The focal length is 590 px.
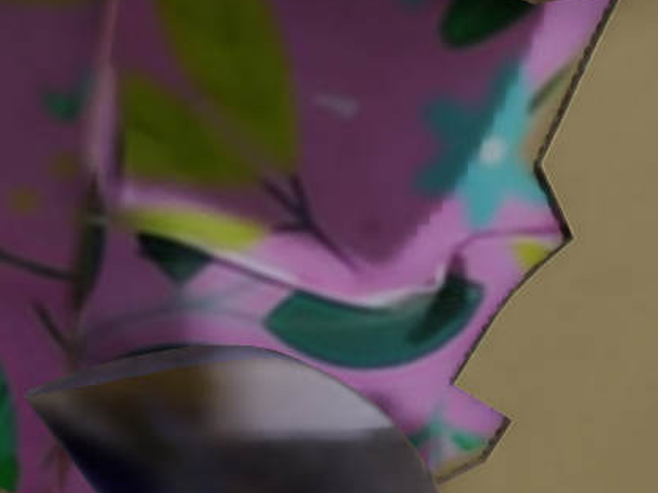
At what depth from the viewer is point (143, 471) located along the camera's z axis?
6.0cm

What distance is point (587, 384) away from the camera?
0.103m

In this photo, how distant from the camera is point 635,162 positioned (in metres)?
0.091

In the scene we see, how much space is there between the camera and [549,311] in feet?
0.323

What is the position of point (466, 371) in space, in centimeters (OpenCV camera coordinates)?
(2.3, 2.2, 10.2)

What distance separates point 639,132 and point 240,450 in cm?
7.2

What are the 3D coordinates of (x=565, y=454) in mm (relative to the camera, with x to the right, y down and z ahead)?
(43, 39, 108)

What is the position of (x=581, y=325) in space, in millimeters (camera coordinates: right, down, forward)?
(42, 14, 100)

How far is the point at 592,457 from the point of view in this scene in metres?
0.108

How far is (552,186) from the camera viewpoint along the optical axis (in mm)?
92

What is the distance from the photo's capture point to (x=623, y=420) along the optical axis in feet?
0.348

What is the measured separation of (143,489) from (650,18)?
0.289ft

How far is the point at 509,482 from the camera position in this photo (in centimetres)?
11.0

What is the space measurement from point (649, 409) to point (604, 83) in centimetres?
5.8

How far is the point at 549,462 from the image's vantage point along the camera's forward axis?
0.108 meters
